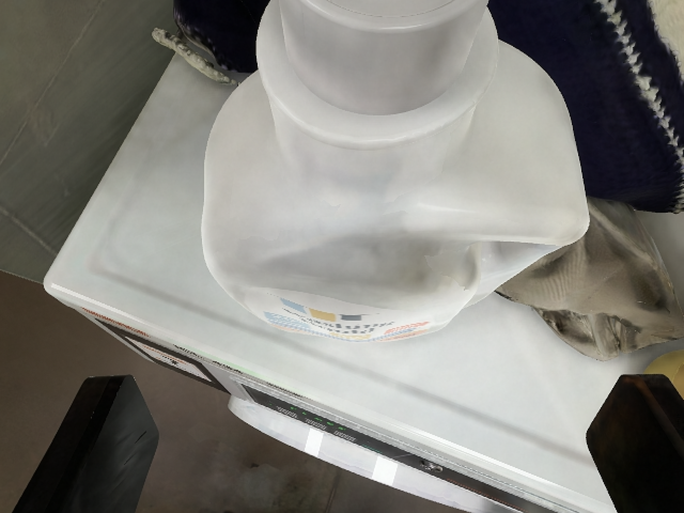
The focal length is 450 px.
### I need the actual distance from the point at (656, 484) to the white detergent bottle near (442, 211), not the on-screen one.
3.3 inches

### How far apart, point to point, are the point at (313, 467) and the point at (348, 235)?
55.0 inches

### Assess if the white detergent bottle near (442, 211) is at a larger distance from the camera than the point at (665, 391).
Yes

